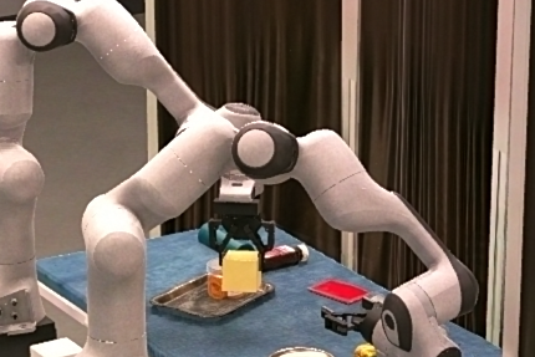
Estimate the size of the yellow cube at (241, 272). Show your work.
True size ≈ 8.7 cm
Endpoints: (241, 292), (242, 251)
Apparent size = sqrt((242 - 241)^2 + (292 - 251)^2) = 41 px
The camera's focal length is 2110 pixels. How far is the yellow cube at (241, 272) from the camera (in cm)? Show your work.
Depth = focal length * true size / apparent size = 2110 * 8.7 / 41 = 447.7 cm
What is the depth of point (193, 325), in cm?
444.6
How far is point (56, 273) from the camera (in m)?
4.765
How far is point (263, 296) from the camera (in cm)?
458.8
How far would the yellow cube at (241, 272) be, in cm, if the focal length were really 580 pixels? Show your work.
Depth = focal length * true size / apparent size = 580 * 8.7 / 41 = 123.1 cm
